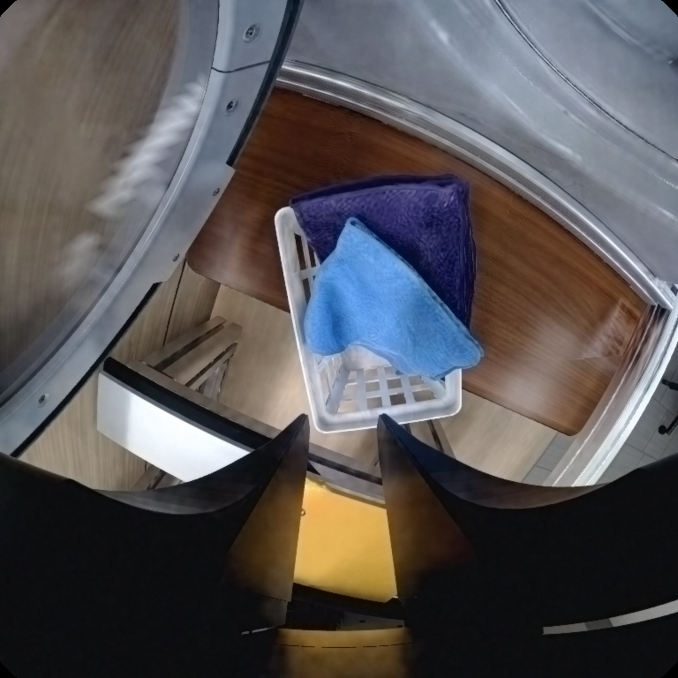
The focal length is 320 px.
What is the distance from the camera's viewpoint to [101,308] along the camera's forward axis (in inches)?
4.43

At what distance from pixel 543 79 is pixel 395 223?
5.03 inches

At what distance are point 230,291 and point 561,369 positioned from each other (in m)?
0.383

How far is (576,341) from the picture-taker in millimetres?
250

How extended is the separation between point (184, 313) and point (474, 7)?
1.131 feet

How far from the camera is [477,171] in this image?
0.216m

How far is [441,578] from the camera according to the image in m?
0.046

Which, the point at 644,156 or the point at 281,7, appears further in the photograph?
the point at 644,156

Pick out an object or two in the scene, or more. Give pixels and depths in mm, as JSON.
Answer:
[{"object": "white basket", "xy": [290, 262], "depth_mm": 192}, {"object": "blue cloth", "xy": [347, 309], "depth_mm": 197}]

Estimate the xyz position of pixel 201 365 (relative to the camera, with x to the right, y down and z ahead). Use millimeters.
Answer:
(-130, 26, 286)

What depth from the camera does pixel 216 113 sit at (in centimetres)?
9.1

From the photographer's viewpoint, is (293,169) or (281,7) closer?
(281,7)

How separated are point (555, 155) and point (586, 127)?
30 millimetres

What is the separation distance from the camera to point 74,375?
0.375ft

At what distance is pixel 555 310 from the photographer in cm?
24.3

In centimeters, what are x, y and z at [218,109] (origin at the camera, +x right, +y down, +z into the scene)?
(-4.3, -8.3, 9.0)

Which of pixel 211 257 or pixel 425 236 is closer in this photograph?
pixel 425 236

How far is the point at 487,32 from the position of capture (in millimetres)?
97
